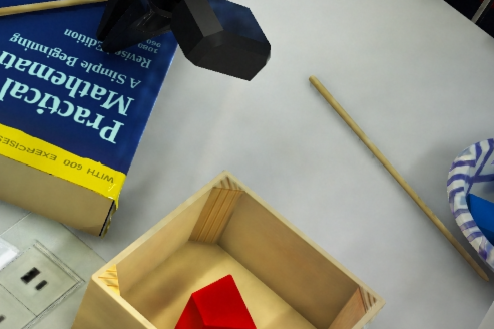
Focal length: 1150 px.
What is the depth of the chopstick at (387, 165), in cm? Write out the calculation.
Physical size ~ 21.0 cm
Endpoints: (309, 76), (488, 280)
Size in pixels = sqrt((488 - 309)**2 + (280 - 76)**2) = 271 px
Depth = focal length * physical size / size in pixels = 1150 * 21.0 / 271 = 89.1 cm
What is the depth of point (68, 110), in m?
0.755
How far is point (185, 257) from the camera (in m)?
0.758
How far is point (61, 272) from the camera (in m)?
0.724
